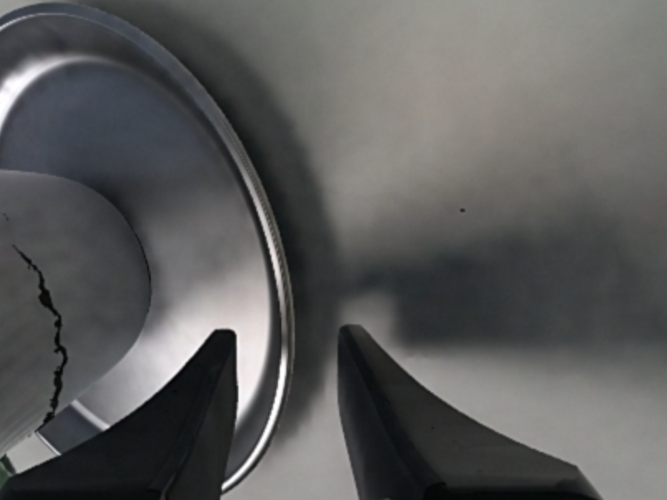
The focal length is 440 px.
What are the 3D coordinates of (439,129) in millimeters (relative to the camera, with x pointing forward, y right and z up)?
(115, 26, 31)

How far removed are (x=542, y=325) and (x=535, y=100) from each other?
55 millimetres

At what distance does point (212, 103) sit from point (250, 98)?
0.02 m

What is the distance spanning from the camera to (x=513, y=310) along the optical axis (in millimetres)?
119

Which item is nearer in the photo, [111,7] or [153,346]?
[111,7]

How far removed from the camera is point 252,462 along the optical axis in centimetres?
14.6

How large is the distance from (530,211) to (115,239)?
0.13 m

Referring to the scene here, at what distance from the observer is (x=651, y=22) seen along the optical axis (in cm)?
9.5

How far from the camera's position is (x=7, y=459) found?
262mm

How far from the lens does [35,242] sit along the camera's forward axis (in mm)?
118

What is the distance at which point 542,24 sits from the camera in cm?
10.2

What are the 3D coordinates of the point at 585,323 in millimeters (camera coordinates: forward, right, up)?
(113, 60, -18)

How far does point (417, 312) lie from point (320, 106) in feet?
0.21

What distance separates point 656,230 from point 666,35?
0.130 ft

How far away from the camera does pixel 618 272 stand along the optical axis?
4.24 inches

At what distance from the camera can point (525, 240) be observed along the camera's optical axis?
113mm

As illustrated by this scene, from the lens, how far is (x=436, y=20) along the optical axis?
0.11m

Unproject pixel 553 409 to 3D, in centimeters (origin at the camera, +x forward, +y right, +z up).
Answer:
(12.1, 5.6, -4.2)

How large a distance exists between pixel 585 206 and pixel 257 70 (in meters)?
0.10

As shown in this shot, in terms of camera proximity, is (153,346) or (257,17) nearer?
(257,17)

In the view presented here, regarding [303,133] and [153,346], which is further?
[153,346]
